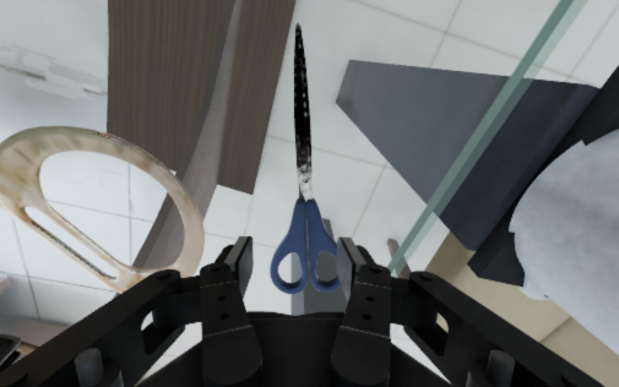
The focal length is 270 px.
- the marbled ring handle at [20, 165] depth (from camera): 0.180 m
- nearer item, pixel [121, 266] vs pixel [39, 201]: pixel [39, 201]
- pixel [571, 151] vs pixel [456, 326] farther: pixel [571, 151]
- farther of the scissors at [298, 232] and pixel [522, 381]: the scissors at [298, 232]
